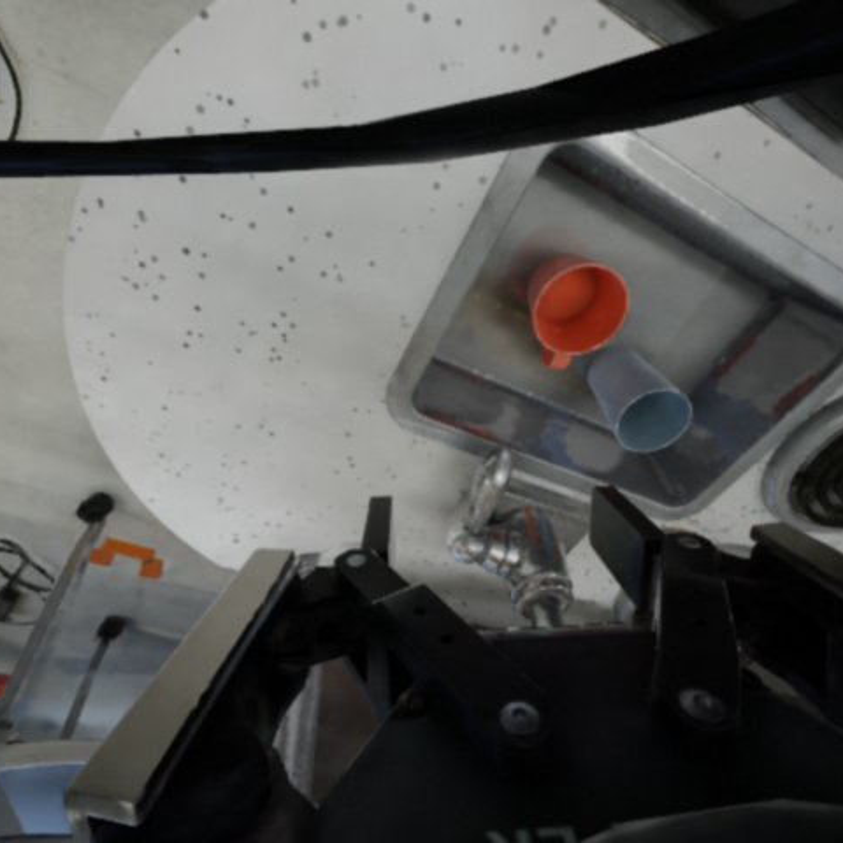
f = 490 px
Looking down the gripper's axis, the fingertips are behind the faucet handle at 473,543 by 10.4 cm.
The surface at 655,410 is at a depth of 34.0 cm.
To reach the grey cup at 643,422, the hand has to go right.
Along its own axes, the gripper should go toward the red cup at 569,288 by 8.0 cm right and 6.7 cm up.
For the jaws to reach the surface at 536,617, they need to travel 4.4 cm right, 10.8 cm down and 7.7 cm forward.
